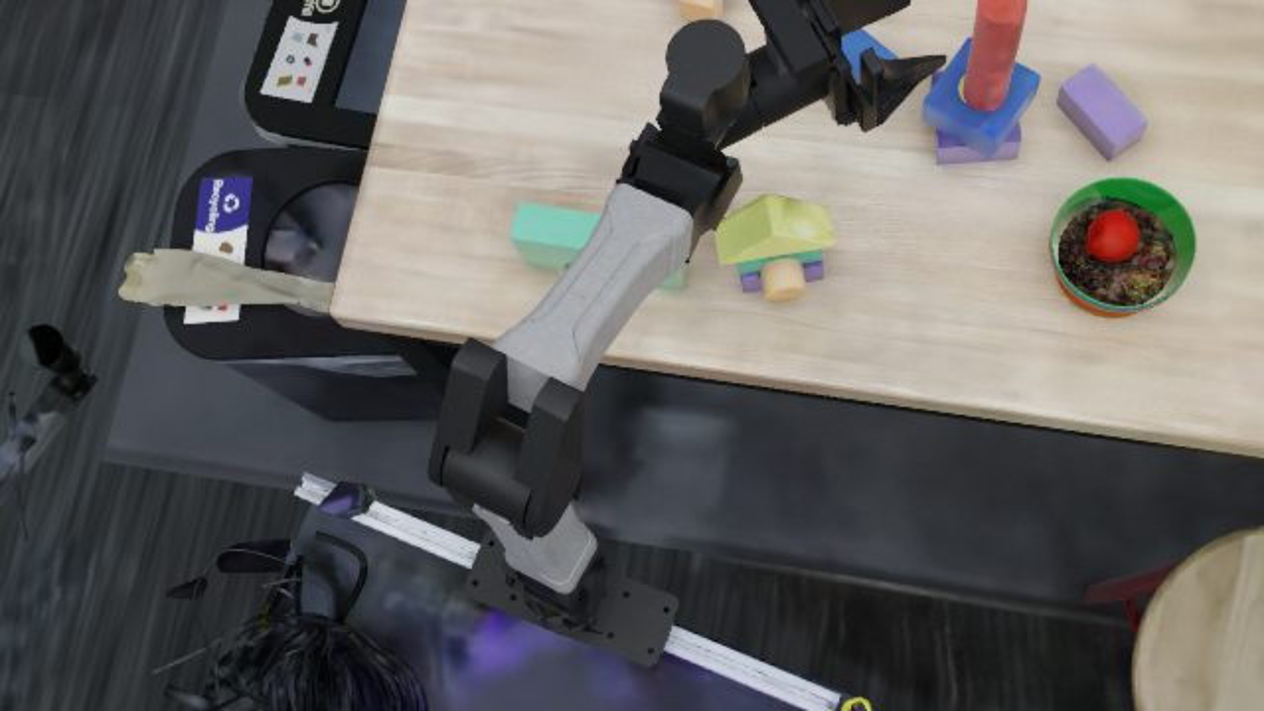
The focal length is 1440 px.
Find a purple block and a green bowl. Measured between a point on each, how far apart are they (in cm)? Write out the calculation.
Purple block: pixel (1118, 125), depth ≈ 129.1 cm
Green bowl: pixel (1099, 192), depth ≈ 126.2 cm
Gap across the image ≈ 6.9 cm
Depth gap = 129.1 - 126.2 = 2.9 cm
Straight-line distance = sqrt(gap across the image^2 + depth gap^2) = sqrt(6.9^2 + 2.9^2) = 7.5 cm
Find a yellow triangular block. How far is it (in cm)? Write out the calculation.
Pixel: (737, 236)
Edges: (767, 193), (777, 254)
Size in pixels = sqrt((777 - 767)^2 + (254 - 193)^2) = 62 px
Real size ≈ 5.6 cm
Distance = focal length * real size / size in pixels = 1440 * 5.6 / 62 = 130.1 cm
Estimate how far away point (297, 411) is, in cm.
243.8
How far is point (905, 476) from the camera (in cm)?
226.3
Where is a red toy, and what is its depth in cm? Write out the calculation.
Pixel: (1122, 237)
Edges: (1112, 209), (1112, 262)
Size in pixels = 262 - 209 = 53 px
Real size ≈ 4.6 cm
Distance = focal length * real size / size in pixels = 1440 * 4.6 / 53 = 125.0 cm
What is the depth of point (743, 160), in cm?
137.7
